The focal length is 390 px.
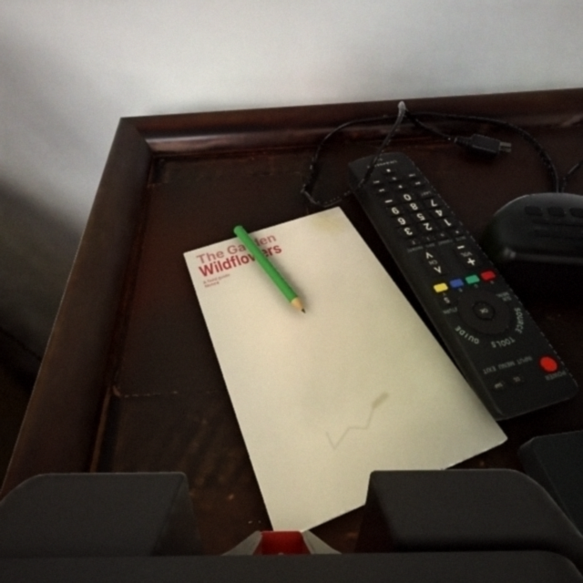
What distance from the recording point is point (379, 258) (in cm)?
28.3

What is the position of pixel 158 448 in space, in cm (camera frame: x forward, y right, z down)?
(20.7, -7.0, 8.3)

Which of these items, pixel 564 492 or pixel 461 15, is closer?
pixel 564 492

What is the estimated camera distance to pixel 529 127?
0.38 metres

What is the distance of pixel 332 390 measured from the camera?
21.5 centimetres

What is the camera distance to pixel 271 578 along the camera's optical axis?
1.32 inches

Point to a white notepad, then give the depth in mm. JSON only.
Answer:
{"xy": [312, 383], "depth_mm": 217}

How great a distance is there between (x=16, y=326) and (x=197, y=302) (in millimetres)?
579

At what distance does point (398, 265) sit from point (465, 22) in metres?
0.26

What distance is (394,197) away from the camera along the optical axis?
0.28 metres

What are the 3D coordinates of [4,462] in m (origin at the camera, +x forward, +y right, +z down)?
(0.577, -0.422, 0.251)

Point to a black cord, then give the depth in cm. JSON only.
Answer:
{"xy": [555, 180], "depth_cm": 32.4}

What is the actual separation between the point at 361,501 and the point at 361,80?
1.227ft

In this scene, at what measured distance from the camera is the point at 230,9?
334 millimetres

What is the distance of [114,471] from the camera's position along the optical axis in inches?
7.89

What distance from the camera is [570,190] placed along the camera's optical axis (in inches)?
12.74

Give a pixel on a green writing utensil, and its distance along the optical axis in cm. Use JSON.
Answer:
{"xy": [296, 299], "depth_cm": 24.4}

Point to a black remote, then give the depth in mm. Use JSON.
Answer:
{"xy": [514, 353], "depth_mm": 213}

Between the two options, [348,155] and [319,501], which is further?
[348,155]

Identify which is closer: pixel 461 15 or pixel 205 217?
pixel 205 217

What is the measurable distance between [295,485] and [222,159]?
28.0 centimetres
